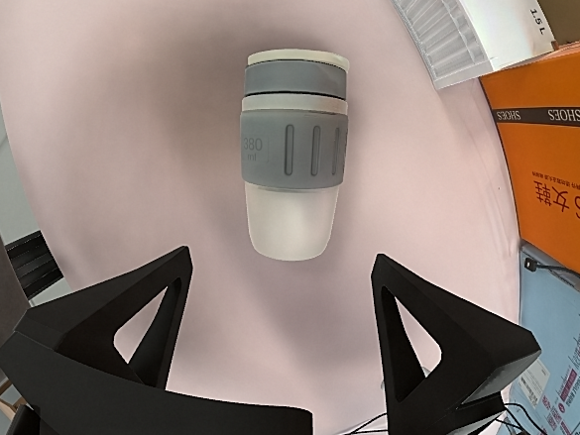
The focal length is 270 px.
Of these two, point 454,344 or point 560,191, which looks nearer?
point 454,344

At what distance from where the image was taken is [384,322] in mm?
99

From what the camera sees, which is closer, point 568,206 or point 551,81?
point 551,81

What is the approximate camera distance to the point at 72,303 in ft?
0.17

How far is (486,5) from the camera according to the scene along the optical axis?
0.11 meters

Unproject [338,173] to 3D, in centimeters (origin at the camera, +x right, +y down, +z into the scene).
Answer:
(3.4, -3.0, 18.5)

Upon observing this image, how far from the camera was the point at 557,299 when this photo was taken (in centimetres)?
19.1

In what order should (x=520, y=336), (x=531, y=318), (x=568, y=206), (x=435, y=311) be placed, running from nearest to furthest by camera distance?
(x=520, y=336) < (x=435, y=311) < (x=568, y=206) < (x=531, y=318)

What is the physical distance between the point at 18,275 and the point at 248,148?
43.7cm

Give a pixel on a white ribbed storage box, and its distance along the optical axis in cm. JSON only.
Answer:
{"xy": [487, 29], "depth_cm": 11.9}

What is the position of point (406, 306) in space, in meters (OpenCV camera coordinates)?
(0.039, 0.030, 0.082)

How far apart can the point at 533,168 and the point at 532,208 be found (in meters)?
0.05

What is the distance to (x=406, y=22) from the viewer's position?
0.20m

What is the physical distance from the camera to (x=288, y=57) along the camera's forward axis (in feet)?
0.48

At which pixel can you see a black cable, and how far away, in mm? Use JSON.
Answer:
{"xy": [528, 262], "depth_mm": 232}

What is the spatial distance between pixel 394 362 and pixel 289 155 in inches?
5.08

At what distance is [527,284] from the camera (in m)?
0.26

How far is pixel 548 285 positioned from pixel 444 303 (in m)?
0.30

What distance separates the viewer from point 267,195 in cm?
18.1
